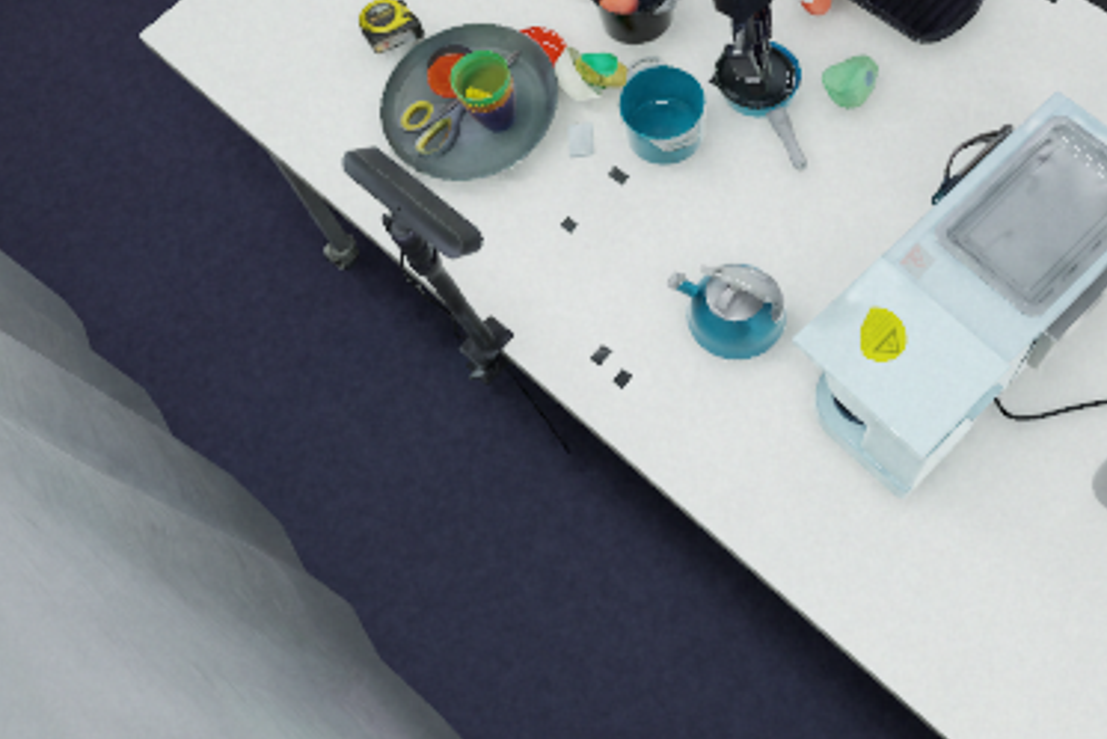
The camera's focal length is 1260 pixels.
Query: What gripper opening do I need for the teal pot @ (675, 99)? I need it in metres. Round it. Answer in a sentence.
Result: It's about 0.1 m across.
Query: Judging from the image, how far is the metal tray @ (1019, 218) from the light blue toaster oven @ (942, 363)? I need it in metres. Round it. Answer in a sentence.
Result: They're about 0.2 m apart.
